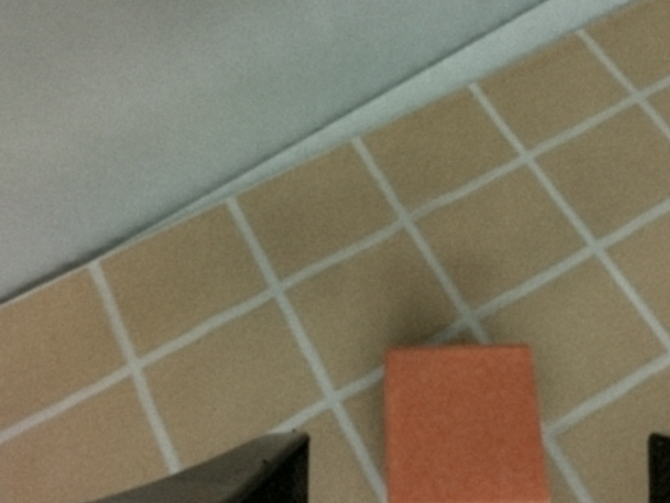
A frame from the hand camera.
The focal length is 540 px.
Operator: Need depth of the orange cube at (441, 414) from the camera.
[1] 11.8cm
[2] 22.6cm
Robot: [1]
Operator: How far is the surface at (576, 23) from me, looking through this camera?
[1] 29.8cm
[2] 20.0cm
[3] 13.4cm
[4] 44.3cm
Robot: [2]
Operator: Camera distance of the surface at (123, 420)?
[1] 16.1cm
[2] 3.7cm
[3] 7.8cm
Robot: [1]
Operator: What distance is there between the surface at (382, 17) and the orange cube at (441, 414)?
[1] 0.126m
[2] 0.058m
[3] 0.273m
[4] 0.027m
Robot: [1]
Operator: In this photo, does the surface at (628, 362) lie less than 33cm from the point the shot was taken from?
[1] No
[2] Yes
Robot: [2]
